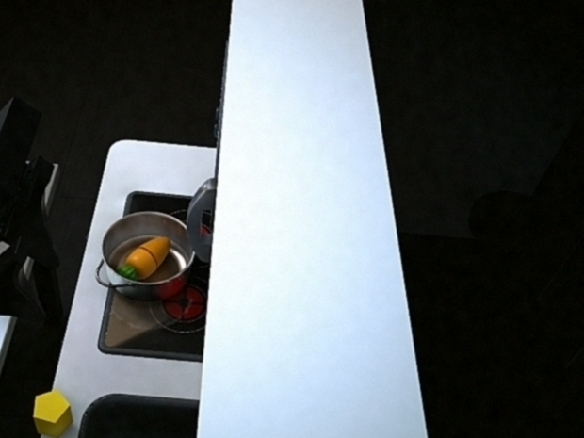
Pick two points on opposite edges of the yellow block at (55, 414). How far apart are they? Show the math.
Physical span ≈ 4.1 cm
Endpoints: (34, 420), (71, 410)
Span in the image = √((71 - 34)² + (420 - 410)²) = 38 px
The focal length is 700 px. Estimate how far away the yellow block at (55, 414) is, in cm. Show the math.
Depth = focal length × physical span / span in the image = 700 × 4.1 / 38 = 75.5 cm
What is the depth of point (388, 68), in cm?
226.4
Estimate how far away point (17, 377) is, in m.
1.440
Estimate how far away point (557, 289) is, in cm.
158.6
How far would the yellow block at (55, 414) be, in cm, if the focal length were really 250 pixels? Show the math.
Depth = focal length × physical span / span in the image = 250 × 4.1 / 38 = 27.0 cm
